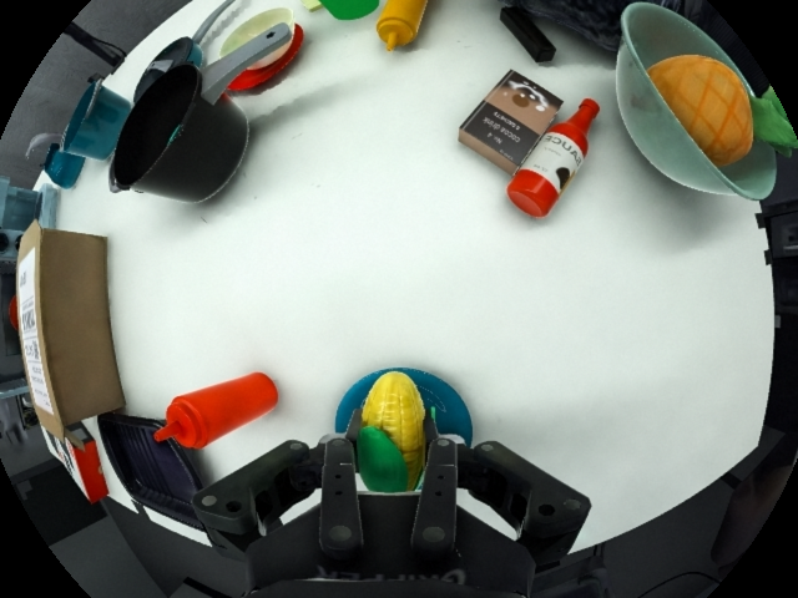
the yellow squeeze bottle @ x=393, y=23 side-to-side offset from the gripper axis (millimetres; positive means right) = -1
fingers-to-small brown carton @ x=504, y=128 vertical offset, tool frame (millimetres; positive means up) = 187
left-right and up-down from the tool axis to the brown cardboard box @ x=64, y=307 (millimetres; positive means right and up) = (-393, 61)
sideways offset of the black pot @ x=213, y=123 from fingertips (millimetres; positive means right) = -135
Up/down to aim the jaws at the yellow squeeze bottle @ x=393, y=23 (camera frame) = up
side shift to align with the small brown carton (millimetres; count right as positive) = 75
